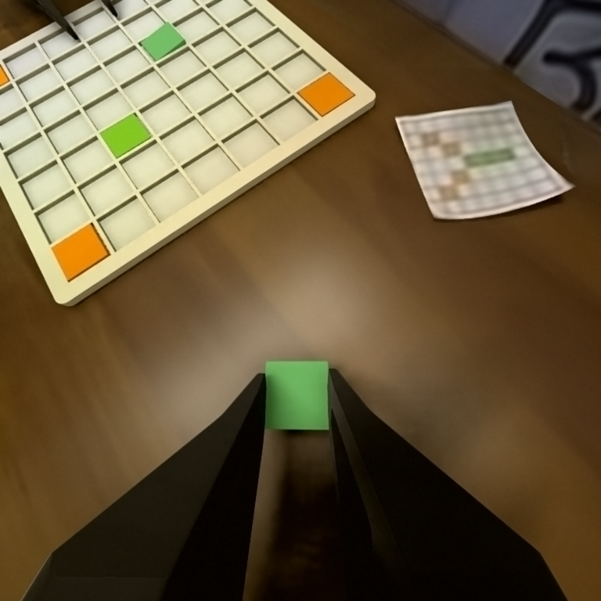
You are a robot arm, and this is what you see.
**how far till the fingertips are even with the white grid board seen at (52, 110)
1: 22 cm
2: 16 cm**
2

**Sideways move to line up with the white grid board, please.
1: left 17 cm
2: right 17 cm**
1

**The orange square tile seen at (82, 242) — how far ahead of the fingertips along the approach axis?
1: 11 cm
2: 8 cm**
2

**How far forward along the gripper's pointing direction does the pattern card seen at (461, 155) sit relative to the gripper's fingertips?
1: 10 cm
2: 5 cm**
1

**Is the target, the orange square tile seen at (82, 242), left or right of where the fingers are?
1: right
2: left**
2

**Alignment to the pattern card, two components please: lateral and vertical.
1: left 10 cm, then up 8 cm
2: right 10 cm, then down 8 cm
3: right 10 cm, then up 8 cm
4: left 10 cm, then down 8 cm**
3

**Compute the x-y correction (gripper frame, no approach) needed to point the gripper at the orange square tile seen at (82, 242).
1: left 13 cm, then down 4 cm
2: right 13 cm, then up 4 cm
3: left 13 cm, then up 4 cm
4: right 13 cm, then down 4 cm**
3

